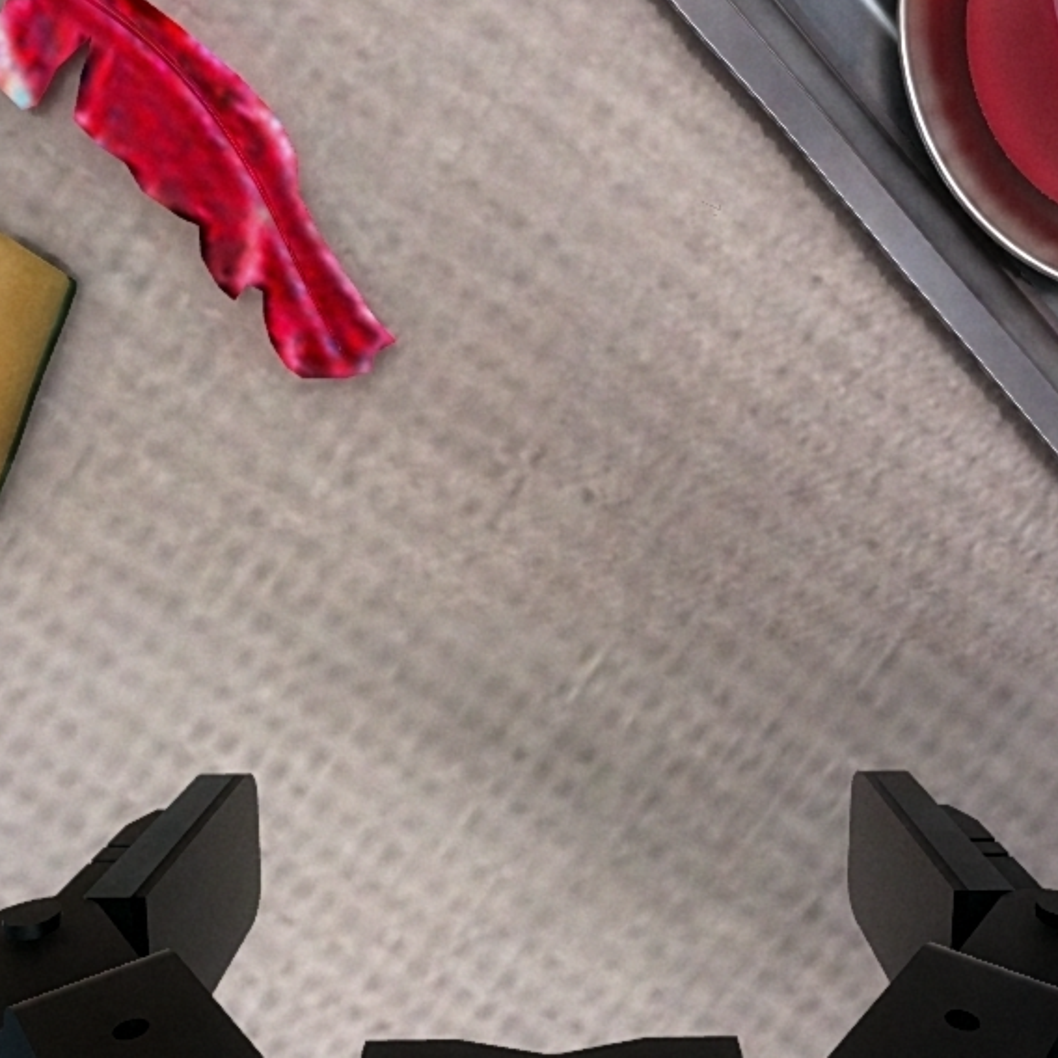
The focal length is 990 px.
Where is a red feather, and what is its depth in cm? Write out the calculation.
Pixel: (133, 77)
Opposite edges: (162, 205), (262, 102)
Apparent span = √((262 - 162)² + (205 - 102)²) = 144 px
Physical span ≈ 3.6 cm
Depth = focal length · physical span / apparent span = 990 · 3.6 / 144 = 24.8 cm
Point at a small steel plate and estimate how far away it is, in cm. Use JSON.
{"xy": [1044, 231], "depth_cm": 24.9}
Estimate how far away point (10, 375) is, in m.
0.245
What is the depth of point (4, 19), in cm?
24.0
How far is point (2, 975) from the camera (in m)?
0.088
